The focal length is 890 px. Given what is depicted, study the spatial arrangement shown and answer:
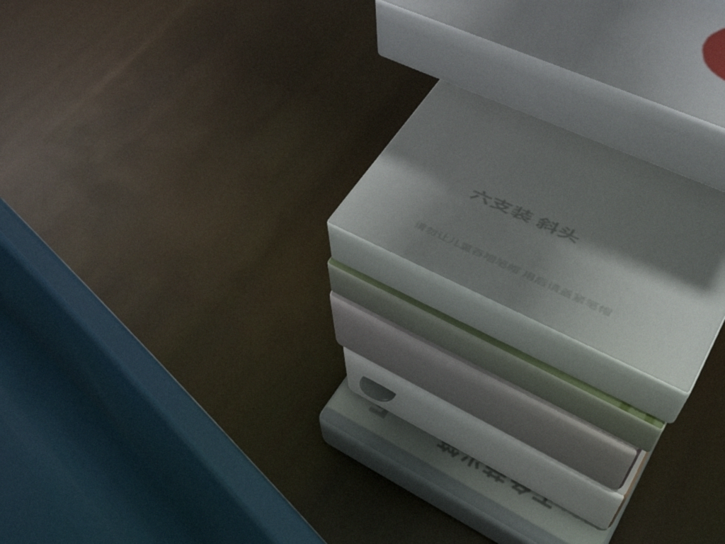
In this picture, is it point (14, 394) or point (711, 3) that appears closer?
point (711, 3)

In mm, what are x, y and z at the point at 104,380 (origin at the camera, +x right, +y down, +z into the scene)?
(-61, 26, 210)

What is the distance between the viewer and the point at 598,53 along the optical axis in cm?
14.4

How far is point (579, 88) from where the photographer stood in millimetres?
143

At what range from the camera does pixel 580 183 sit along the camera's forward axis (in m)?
0.183

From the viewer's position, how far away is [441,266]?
6.81 inches

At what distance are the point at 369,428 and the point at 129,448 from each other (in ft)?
0.207

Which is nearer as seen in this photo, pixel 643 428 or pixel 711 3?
pixel 711 3

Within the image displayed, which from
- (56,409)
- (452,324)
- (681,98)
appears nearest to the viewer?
(681,98)

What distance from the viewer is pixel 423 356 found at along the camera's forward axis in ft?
0.648

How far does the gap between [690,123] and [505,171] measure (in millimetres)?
54

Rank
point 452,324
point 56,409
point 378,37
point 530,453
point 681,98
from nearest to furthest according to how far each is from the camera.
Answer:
1. point 681,98
2. point 378,37
3. point 452,324
4. point 530,453
5. point 56,409

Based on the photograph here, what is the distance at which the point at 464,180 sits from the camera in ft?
0.607

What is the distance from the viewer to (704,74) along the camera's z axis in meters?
0.140

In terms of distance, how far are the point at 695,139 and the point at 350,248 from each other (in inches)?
2.85

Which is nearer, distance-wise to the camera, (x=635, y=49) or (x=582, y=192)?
(x=635, y=49)

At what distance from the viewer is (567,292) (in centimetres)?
16.8

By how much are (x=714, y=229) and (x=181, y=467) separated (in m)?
0.123

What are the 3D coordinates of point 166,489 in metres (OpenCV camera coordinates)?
(-0.050, 0.055, 0.225)

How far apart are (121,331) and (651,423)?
0.111 meters

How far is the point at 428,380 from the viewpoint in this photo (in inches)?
8.08

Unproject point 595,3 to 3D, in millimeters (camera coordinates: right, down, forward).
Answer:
(39, -46, 150)

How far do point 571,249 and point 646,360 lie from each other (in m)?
0.027
